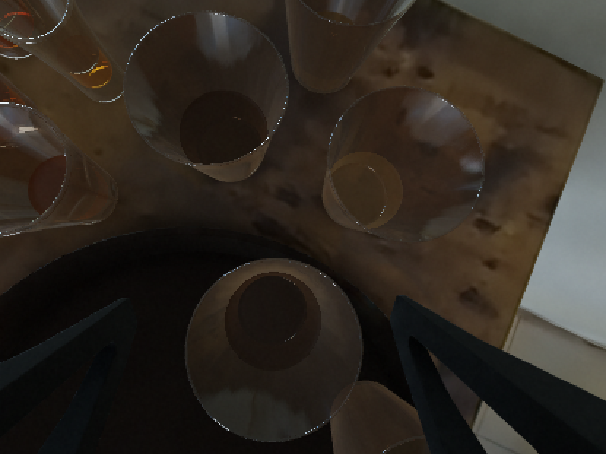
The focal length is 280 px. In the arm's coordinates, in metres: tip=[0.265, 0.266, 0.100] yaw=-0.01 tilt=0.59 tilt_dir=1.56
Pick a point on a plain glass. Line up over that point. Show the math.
Plain glass: pixel (273, 320)
Going straight down, the gripper lands at: (267, 287)
Error right in the picture ≈ 0.004 m
Error up in the picture ≈ -0.020 m
Picture right, in the arm's axes = (cos(yaw), sin(yaw)) = (cos(-0.01), sin(-0.01)) = (1.000, -0.010)
Picture up, in the arm's axes = (-sin(yaw), cos(yaw)) = (0.010, 1.000)
Move = error right × picture right + error up × picture up = 0.004 × (1.000, -0.010) + (-0.020) × (0.010, 1.000) = (0.004, -0.020) m
Goal = tip + move = (0.265, 0.266) + (0.004, -0.020) = (0.269, 0.246) m
Distance to move = √(0.004² + (-0.020)²) = 0.02040 m
Lined up before moving (within 0.02 m)? 0.02040 ≥ 0.02, so no
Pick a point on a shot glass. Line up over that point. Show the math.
Shot glass: pixel (41, 28)
Going straight down, the gripper lands at: (267, 287)
Error right in the picture ≈ -0.138 m
Error up in the picture ≈ 0.158 m
Picture right, in the arm's axes = (cos(yaw), sin(yaw)) = (cos(-0.01), sin(-0.01)) = (1.000, -0.010)
Picture up, in the arm's axes = (-sin(yaw), cos(yaw)) = (0.010, 1.000)
Move = error right × picture right + error up × picture up = -0.138 × (1.000, -0.010) + 0.158 × (0.010, 1.000) = (-0.136, 0.159) m
Goal = tip + move = (0.265, 0.266) + (-0.136, 0.159) = (0.129, 0.425) m
Distance to move = √((-0.136)² + 0.159²) = 0.209 m
Lined up before moving (within 0.02 m)? 0.209 ≥ 0.02, so no
